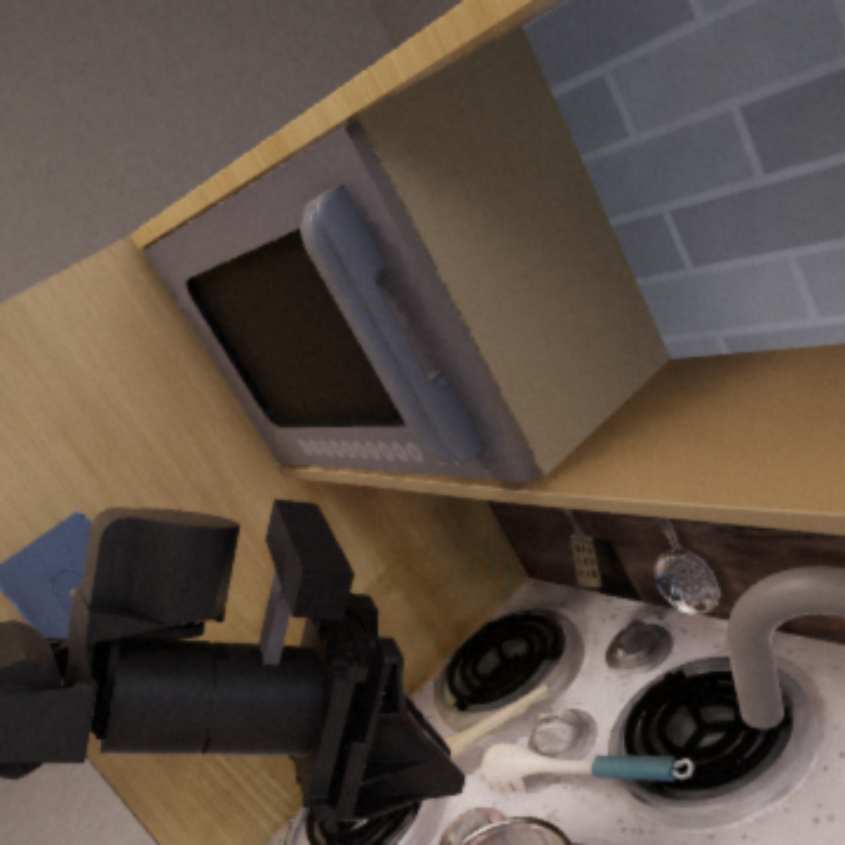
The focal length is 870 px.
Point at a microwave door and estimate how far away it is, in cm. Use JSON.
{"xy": [271, 311], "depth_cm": 55.8}
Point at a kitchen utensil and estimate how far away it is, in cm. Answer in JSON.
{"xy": [517, 764], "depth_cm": 59.7}
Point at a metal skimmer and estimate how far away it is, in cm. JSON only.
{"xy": [677, 569], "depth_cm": 63.8}
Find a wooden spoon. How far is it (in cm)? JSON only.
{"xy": [496, 724], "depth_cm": 64.9}
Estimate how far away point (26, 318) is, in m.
0.595
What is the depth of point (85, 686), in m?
0.394
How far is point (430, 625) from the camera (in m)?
0.777
